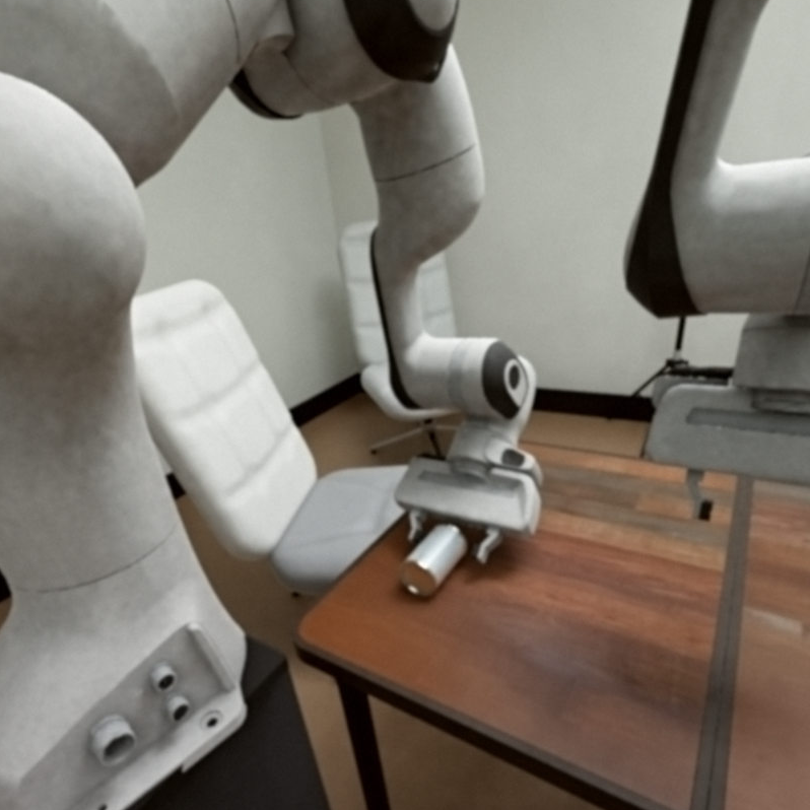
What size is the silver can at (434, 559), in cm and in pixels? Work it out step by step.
Real size ~ 10.2 cm
Endpoints: (408, 588), (459, 532)
Apparent size = sqrt((459 - 408)**2 + (588 - 532)**2) = 76 px
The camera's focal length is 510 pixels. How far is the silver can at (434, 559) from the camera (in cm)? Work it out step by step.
Distance = focal length * real size / apparent size = 510 * 10.2 / 76 = 68.4 cm
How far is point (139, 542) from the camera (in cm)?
32.5
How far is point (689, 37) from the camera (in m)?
0.284
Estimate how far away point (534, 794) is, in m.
1.138
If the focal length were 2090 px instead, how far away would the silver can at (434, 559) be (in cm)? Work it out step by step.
Distance = focal length * real size / apparent size = 2090 * 10.2 / 76 = 280.5 cm
